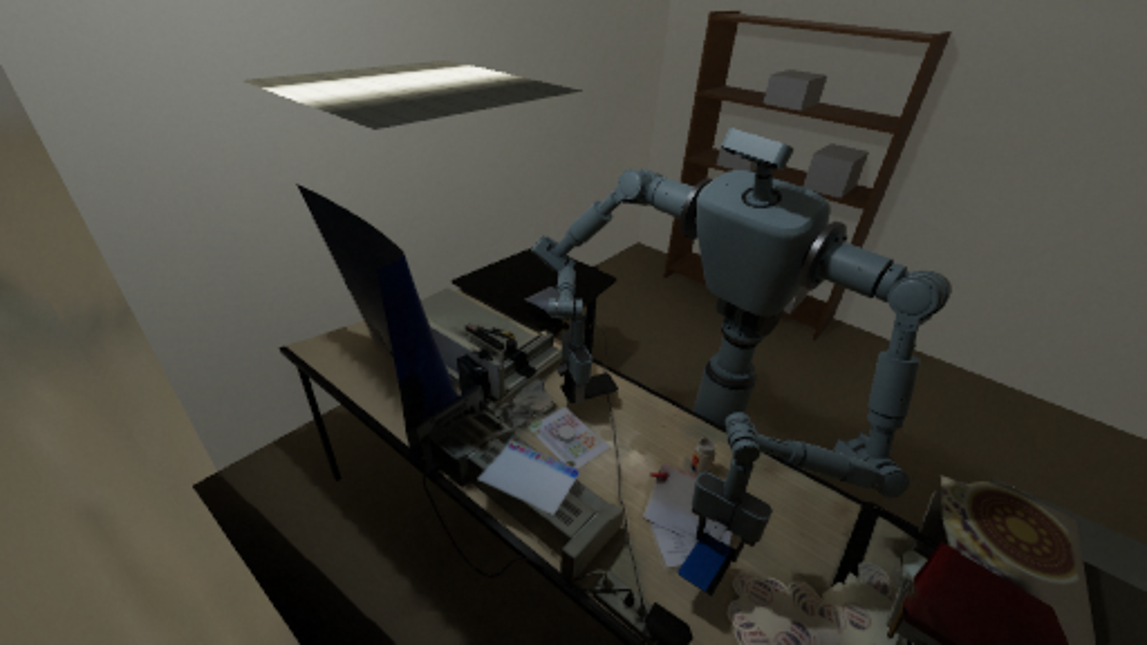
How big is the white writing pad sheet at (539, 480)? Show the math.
Physical size ≈ 21.0 cm
Edges: (494, 459), (566, 493)
Size in pixels = √((566 - 494)² + (493 - 459)²) = 80 px
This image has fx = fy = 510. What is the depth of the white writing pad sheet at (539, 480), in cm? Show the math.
Depth = focal length × physical size / size in pixels = 510 × 21.0 / 80 = 133.9 cm
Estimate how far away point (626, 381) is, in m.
1.77
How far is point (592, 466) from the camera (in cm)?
146.3
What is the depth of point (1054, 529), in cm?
114.6
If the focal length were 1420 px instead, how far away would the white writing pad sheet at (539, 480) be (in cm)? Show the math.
Depth = focal length × physical size / size in pixels = 1420 × 21.0 / 80 = 372.8 cm
